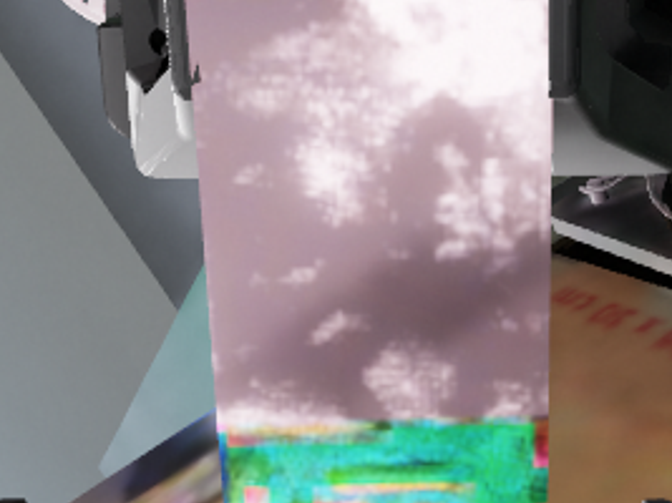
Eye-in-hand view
The estimated distance from the circuit board at (313, 74) to point (288, 38) is 5 mm.
Measured in 3D, the distance from point (570, 111) to point (325, 350) is 40 mm.
The segment joining point (300, 44) and point (325, 343) has a length of 35 mm.
